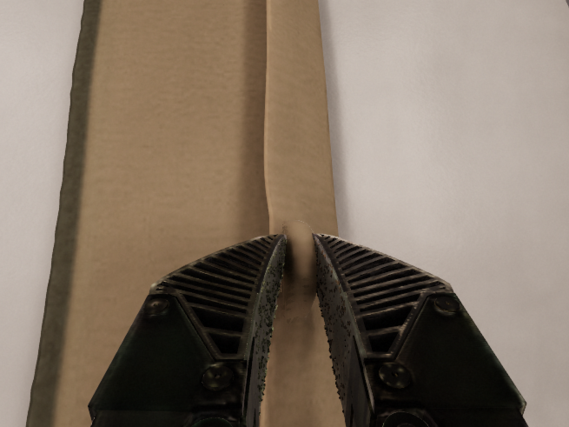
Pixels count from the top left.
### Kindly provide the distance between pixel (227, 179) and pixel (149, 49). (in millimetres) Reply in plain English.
Pixel (227, 179) and pixel (149, 49) sit about 90 millimetres from each other.

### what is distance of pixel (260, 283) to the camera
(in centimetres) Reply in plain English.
The estimated depth of pixel (260, 283) from the camera is 9.5 centimetres.

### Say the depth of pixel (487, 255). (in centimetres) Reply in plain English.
From the lens, pixel (487, 255) is about 19.1 centimetres away.

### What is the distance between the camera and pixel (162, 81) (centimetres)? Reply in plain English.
The z-distance from the camera to pixel (162, 81) is 21.0 centimetres.

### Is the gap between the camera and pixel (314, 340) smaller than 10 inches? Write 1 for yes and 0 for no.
1

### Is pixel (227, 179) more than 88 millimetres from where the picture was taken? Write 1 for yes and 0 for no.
1

